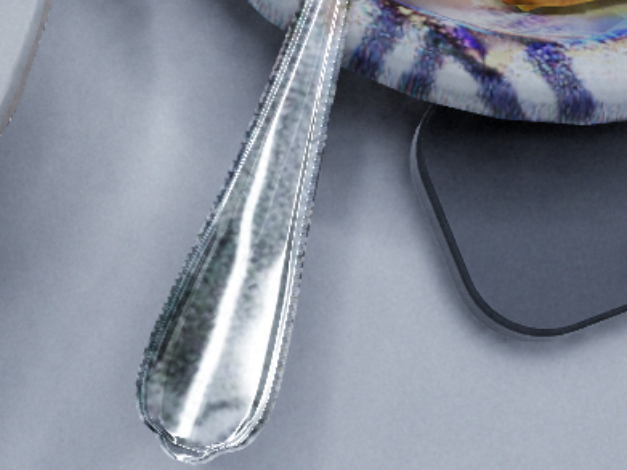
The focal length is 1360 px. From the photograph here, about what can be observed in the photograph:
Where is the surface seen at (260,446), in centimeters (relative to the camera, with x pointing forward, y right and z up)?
(23.3, -0.9, -3.6)

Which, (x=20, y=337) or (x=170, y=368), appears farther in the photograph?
(x=20, y=337)

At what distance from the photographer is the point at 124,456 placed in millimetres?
232

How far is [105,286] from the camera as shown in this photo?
23.8cm

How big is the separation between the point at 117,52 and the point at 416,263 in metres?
0.066

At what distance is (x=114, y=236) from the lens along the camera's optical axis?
9.42 inches

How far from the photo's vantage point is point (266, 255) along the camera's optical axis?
196 mm

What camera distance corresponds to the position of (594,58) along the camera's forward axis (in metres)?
0.206

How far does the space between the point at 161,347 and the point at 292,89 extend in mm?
43

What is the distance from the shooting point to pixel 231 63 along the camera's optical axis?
0.245m

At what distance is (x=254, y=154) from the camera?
200mm

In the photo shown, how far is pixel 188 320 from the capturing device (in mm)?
192

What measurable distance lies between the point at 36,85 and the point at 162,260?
0.039 m

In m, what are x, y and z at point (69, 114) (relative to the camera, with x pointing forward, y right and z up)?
(0.243, -0.044, 0.021)

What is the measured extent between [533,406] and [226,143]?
0.071 meters

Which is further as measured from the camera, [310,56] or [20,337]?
[20,337]
